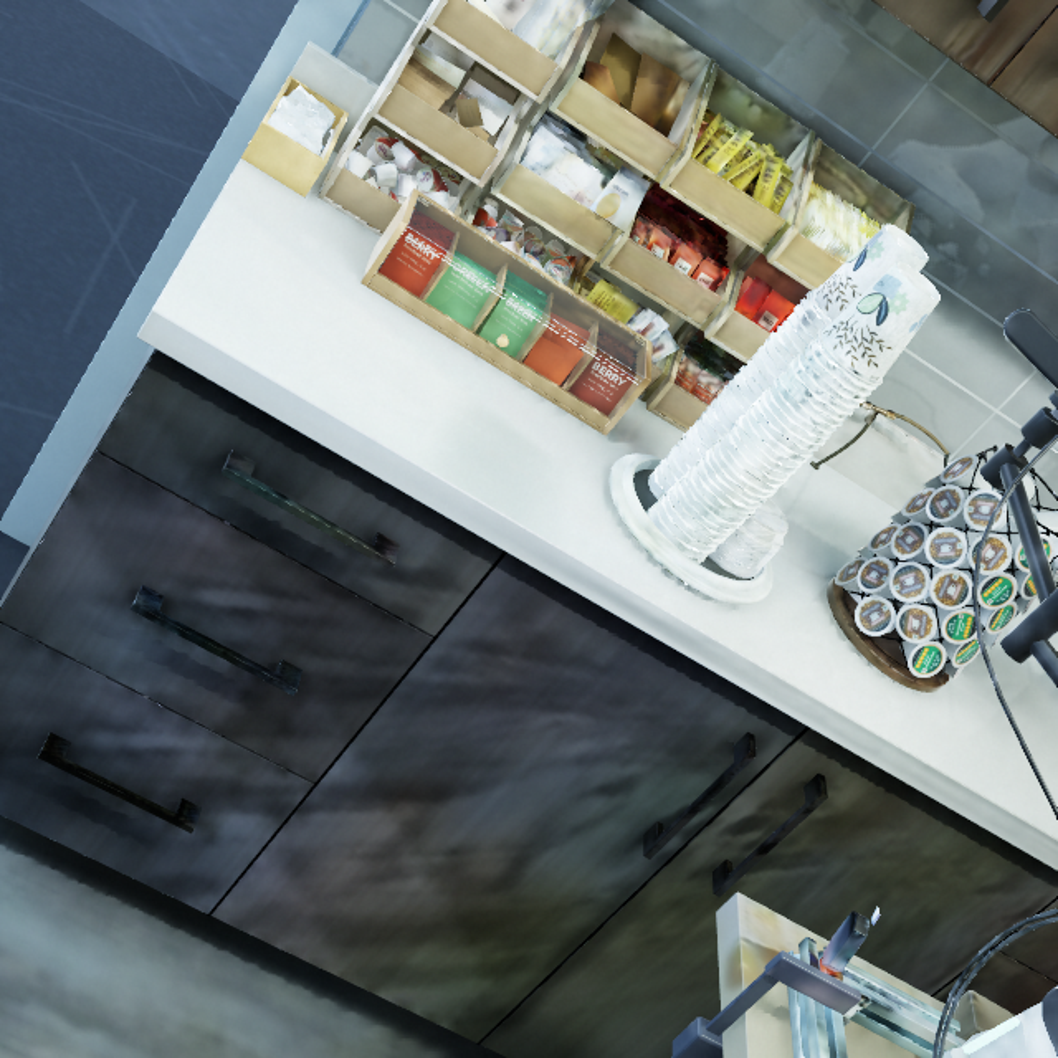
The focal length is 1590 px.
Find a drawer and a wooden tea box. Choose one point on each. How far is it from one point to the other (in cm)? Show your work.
Drawer: at (66, 772), depth ~ 199.4 cm
Wooden tea box: at (589, 371), depth ~ 194.2 cm
Offset in the image plane ~ 82.2 cm
Depth offset = 199.4 - 194.2 = 5.2 cm
Straight-line distance = sqrt(offset in the image plane**2 + depth offset**2) = sqrt(82.2**2 + 5.2**2) = 82.4 cm
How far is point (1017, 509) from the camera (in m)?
1.31
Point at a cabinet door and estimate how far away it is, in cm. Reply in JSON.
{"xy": [630, 754], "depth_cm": 191.9}
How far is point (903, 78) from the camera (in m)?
2.04
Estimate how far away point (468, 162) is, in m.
1.96
